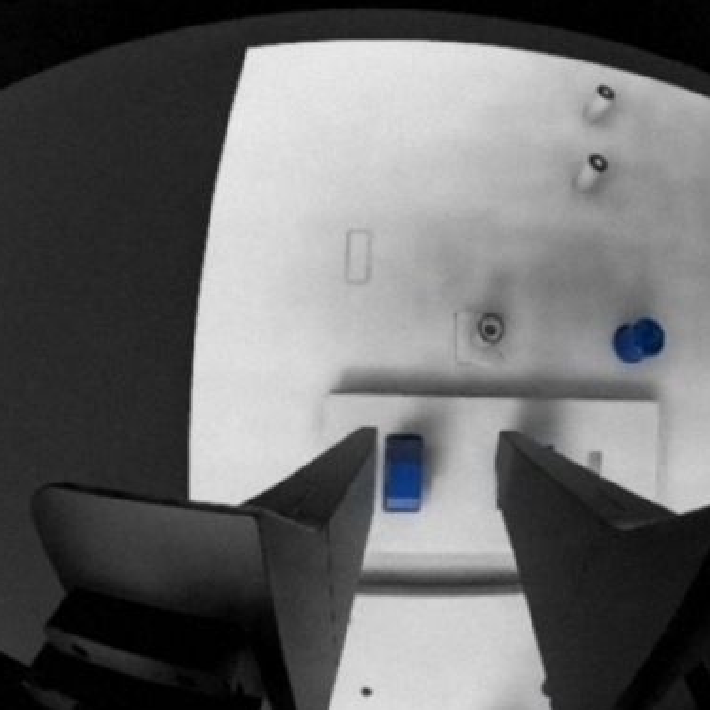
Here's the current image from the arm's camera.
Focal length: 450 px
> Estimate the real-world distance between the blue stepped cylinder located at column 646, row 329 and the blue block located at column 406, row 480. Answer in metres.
0.096 m
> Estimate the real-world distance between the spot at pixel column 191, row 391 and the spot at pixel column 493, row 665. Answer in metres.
0.143 m
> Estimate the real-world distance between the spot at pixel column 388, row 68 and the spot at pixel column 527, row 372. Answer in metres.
0.140 m
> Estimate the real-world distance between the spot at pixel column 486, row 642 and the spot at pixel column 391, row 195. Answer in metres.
0.161 m
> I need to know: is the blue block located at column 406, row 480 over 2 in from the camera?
yes
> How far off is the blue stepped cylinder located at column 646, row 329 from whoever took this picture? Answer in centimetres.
12.9 cm
